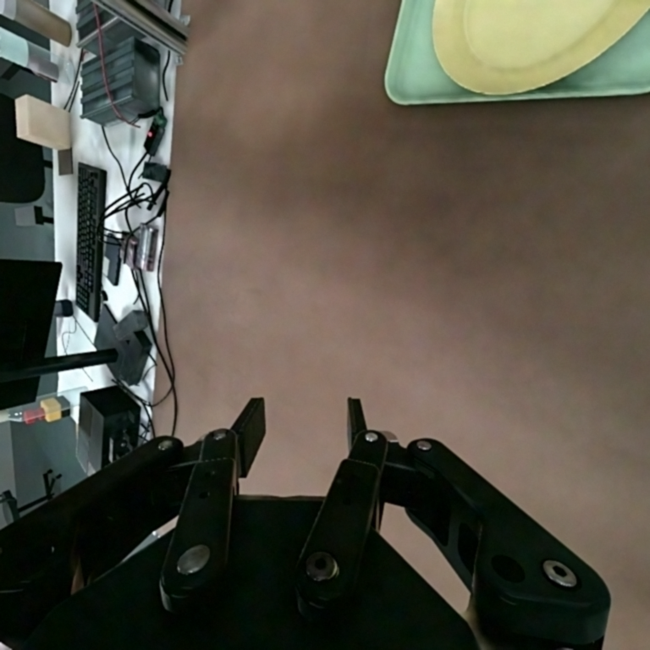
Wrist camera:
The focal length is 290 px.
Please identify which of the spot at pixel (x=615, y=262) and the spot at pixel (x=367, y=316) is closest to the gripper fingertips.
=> The spot at pixel (x=367, y=316) is nearer.
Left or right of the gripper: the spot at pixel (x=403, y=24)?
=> Right, as far as I can tell.
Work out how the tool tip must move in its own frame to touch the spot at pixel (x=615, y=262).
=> The gripper should go 27.1 cm to the right, 8.7 cm up and 13.2 cm forward.
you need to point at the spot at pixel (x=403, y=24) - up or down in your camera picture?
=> The gripper should go up.
